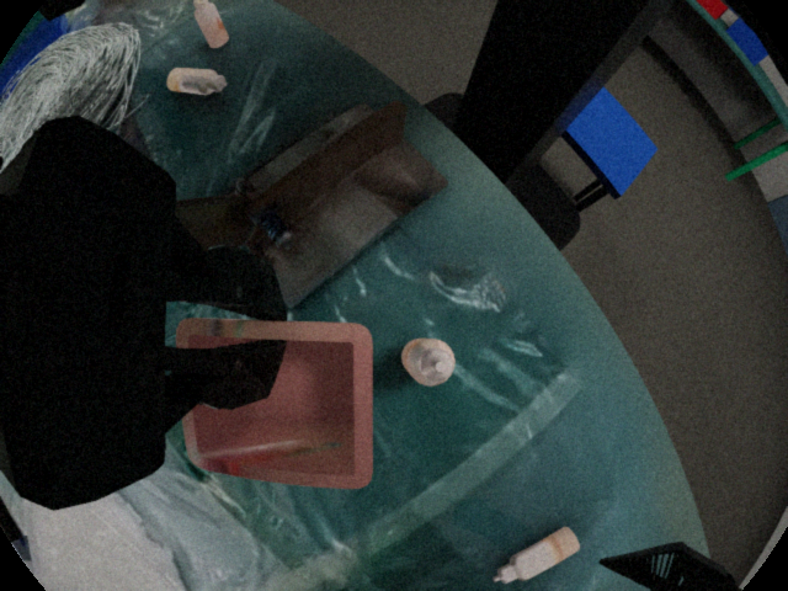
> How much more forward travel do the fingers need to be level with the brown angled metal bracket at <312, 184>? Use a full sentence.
The along-axis distance from the fingertips to the brown angled metal bracket works out to 49 mm.
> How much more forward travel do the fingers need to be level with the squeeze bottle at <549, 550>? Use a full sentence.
The along-axis distance from the fingertips to the squeeze bottle at <549, 550> works out to 96 mm.
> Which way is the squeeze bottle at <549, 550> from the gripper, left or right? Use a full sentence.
Horizontally, the squeeze bottle at <549, 550> is offset from the gripper to the right.
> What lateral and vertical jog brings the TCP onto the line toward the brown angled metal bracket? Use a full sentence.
To aim the arm at the brown angled metal bracket, jog it 0 mm right and 129 mm up.
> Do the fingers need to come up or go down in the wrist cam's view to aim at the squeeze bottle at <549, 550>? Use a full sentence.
Seen from the hand camera, aiming at the squeeze bottle at <549, 550> calls for a shift down.
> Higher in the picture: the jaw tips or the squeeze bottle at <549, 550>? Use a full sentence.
The jaw tips are higher in the picture.
